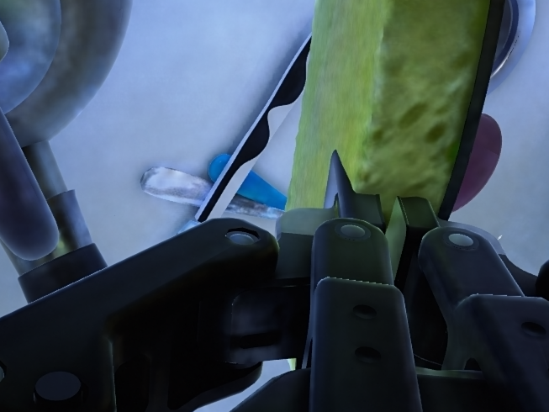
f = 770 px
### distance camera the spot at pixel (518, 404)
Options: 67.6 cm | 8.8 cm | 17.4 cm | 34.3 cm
8.8 cm

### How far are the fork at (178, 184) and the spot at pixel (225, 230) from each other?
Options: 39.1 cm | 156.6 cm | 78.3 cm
39.1 cm

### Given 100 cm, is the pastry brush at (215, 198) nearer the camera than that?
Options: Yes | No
Yes

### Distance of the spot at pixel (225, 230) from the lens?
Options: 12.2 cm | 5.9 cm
12.2 cm

